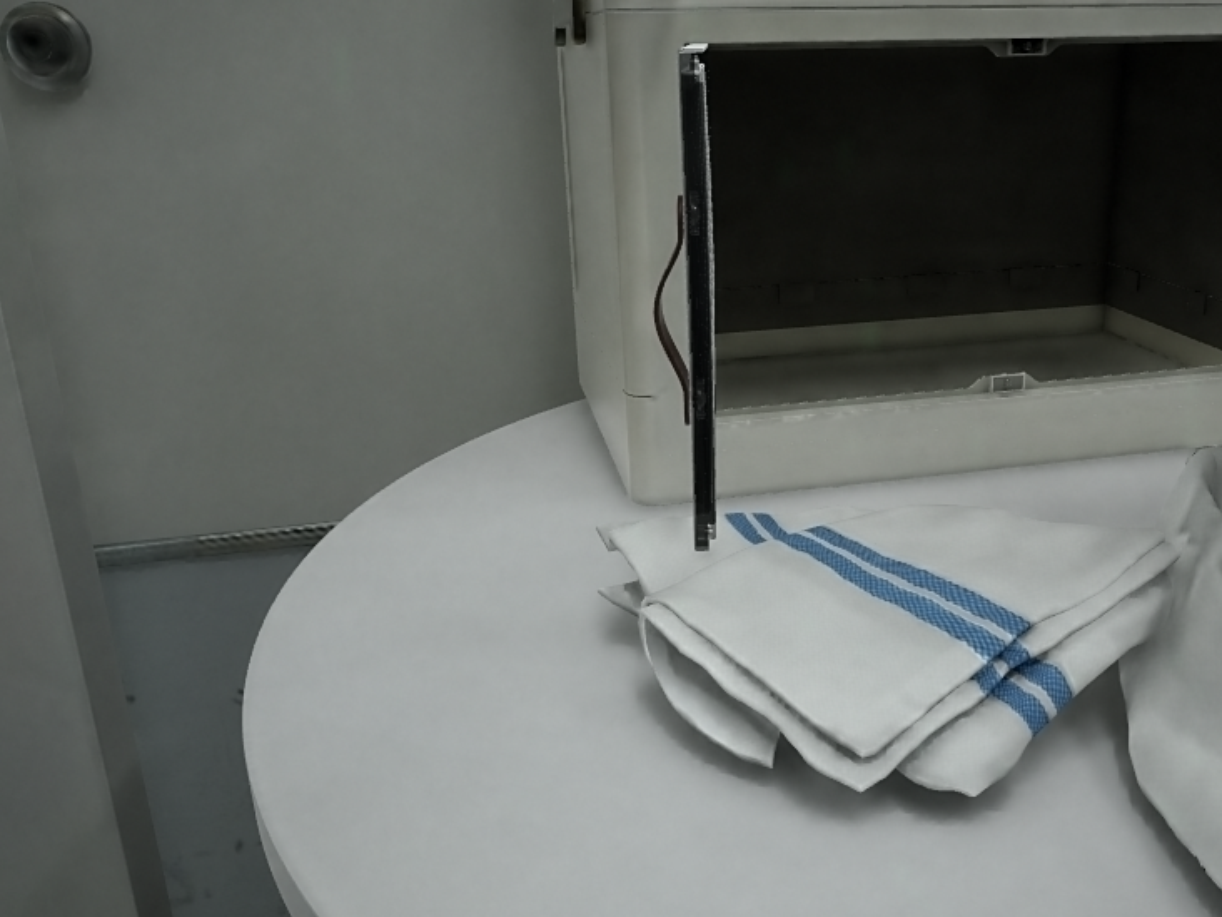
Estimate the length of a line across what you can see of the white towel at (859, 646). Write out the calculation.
True size ~ 18.1 cm
Endpoints: (641, 640), (1121, 655)
Size in pixels = sqrt((1121 - 641)**2 + (655 - 640)**2) = 480 px
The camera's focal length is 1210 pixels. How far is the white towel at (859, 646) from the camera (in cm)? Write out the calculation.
Depth = focal length * true size / size in pixels = 1210 * 18.1 / 480 = 45.6 cm
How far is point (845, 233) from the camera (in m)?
0.98
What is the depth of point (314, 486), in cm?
104.8
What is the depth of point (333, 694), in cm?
50.4
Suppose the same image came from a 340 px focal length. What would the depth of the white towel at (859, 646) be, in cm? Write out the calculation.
Depth = focal length * true size / size in pixels = 340 * 18.1 / 480 = 12.8 cm
